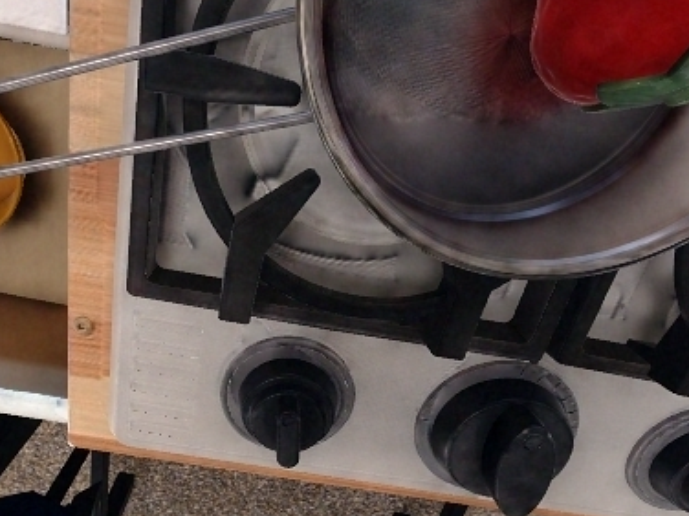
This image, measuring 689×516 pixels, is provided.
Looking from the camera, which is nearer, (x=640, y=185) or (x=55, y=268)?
(x=640, y=185)

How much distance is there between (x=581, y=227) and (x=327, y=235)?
6.5 cm

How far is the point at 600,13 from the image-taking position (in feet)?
0.238

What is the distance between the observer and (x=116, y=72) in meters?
0.119

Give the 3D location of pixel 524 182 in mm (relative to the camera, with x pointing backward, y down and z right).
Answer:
(-114, -19, 43)

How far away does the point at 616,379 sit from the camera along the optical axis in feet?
0.551

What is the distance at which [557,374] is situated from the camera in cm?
16.4

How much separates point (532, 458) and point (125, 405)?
0.141m

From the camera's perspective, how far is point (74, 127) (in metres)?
0.122

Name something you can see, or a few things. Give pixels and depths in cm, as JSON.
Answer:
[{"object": "stove knob", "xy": [281, 412], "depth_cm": 12.9}]

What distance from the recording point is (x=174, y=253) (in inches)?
5.07

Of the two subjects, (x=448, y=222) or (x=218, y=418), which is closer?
(x=448, y=222)

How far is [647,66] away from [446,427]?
0.122m

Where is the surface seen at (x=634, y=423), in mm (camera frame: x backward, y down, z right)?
(-176, 61, 103)

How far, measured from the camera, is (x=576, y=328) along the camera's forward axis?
0.144m

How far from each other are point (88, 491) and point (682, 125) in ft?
1.066

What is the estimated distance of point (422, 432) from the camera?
16.3cm

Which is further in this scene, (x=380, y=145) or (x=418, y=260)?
(x=418, y=260)
